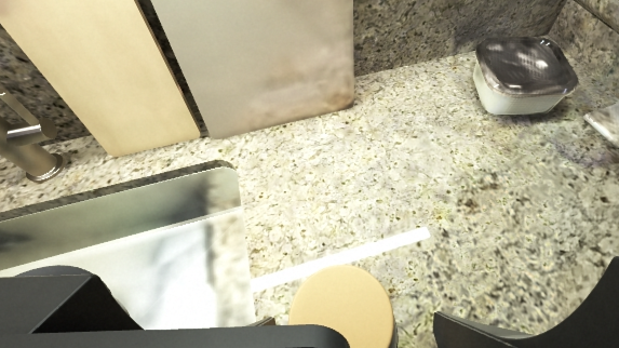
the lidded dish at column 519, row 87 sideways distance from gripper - right: 25.3 cm
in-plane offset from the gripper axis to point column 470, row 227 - right: 16.1 cm, then down: 12.0 cm
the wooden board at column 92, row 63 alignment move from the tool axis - left: 31.2 cm, then up: 8.3 cm
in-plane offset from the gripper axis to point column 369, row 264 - right: 2.8 cm, then down: 14.7 cm
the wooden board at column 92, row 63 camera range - 39.3 cm
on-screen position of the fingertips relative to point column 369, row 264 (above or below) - below
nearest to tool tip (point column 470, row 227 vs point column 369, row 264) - point column 369, row 264
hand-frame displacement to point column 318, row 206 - left: 4.0 cm, then down: 10.6 cm, then forward: 27.3 cm
